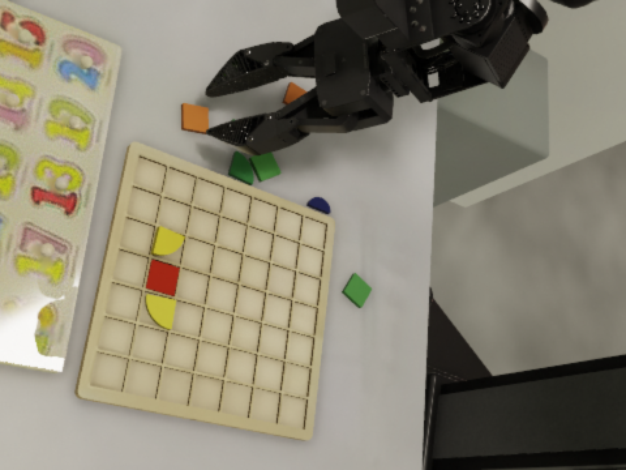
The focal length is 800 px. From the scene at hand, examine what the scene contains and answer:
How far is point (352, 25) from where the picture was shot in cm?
56.3

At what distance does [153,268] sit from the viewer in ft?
2.307

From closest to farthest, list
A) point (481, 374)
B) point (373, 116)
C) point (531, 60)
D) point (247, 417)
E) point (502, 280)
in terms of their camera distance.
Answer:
point (373, 116)
point (247, 417)
point (531, 60)
point (481, 374)
point (502, 280)

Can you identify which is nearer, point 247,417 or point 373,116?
point 373,116

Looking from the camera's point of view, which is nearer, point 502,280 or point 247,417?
point 247,417

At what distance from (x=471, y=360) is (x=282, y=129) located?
0.957 m

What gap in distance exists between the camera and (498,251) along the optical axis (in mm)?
2061

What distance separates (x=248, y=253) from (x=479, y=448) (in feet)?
1.993

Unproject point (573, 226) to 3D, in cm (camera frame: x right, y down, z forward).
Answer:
(74.5, -2.4, 226.0)

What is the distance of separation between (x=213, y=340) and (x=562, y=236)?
5.574ft

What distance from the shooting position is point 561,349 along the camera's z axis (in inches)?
82.51

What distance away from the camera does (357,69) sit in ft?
2.126

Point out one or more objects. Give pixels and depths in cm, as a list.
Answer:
- wooden grid board [226, 359]: 72.3 cm

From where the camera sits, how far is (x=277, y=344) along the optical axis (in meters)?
0.757

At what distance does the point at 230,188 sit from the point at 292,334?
15.3cm

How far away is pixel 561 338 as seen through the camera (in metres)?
2.107

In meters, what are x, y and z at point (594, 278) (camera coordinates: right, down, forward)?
(0.802, 0.125, 2.251)

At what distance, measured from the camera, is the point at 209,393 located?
0.706 metres
